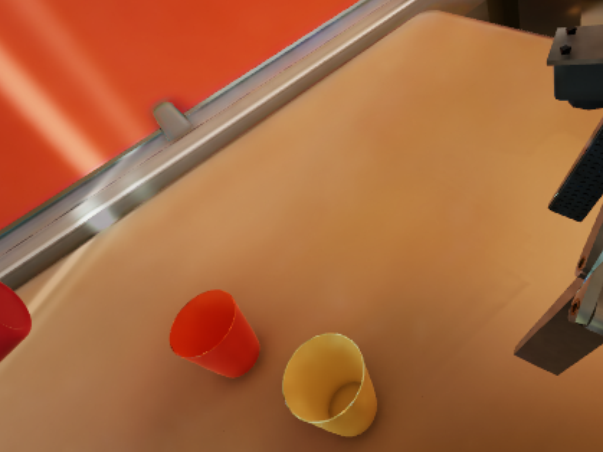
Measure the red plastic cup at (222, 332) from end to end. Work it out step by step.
Physical size ≈ 10.0 cm
Edge pixels: (178, 313), (260, 349)
Size in the image = √((260 − 178)² + (349 − 313)²) = 90 px
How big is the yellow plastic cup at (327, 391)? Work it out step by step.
Physical size ≈ 9.0 cm
Edge pixels: (309, 338), (343, 435)
Size in the image = √((343 − 309)² + (435 − 338)²) = 103 px
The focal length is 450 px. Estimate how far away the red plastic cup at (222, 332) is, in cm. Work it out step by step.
Distance = focal length × physical size ÷ size in the image = 450 × 10.0 ÷ 90 = 50.0 cm
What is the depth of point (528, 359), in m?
0.217
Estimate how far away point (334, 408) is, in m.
0.460
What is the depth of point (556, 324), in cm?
18.7
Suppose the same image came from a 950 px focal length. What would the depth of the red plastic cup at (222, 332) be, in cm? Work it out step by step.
Distance = focal length × physical size ÷ size in the image = 950 × 10.0 ÷ 90 = 105.6 cm
